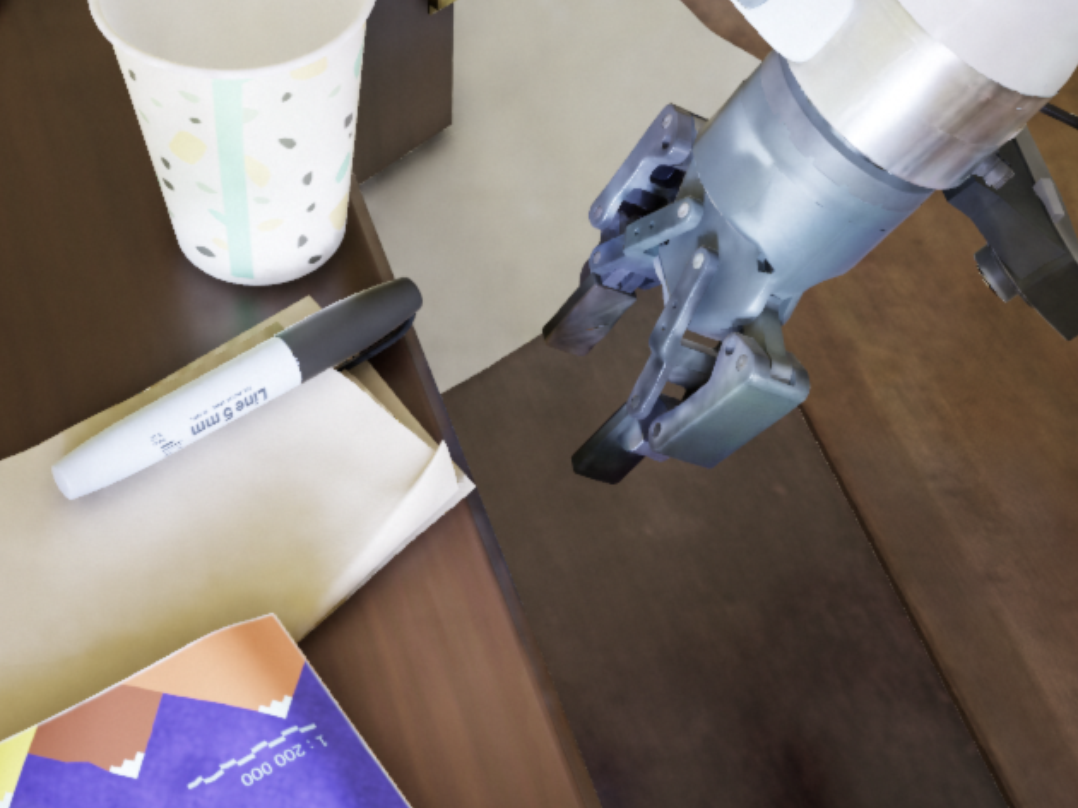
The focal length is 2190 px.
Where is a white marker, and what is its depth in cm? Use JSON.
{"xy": [171, 425], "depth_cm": 69.7}
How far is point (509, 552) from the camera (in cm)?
100.6
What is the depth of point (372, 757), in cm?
61.2
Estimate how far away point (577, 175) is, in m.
1.168
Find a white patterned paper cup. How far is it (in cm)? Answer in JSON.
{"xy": [271, 132], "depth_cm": 69.6}
